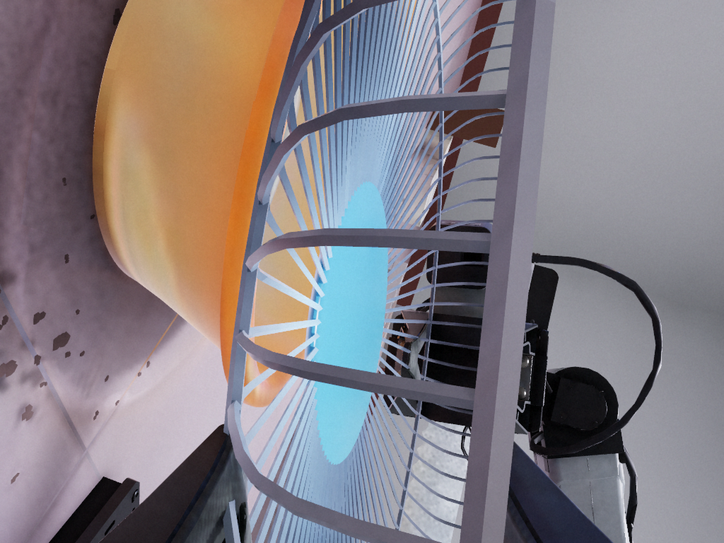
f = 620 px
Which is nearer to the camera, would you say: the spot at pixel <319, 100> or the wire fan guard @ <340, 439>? spot at pixel <319, 100>
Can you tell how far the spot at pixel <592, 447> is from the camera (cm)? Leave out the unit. 44.6
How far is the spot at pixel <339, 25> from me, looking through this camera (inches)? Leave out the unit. 2.7
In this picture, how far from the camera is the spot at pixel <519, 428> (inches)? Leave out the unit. 14.2
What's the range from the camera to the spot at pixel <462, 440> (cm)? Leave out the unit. 43.2
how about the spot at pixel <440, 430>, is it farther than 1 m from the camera yes
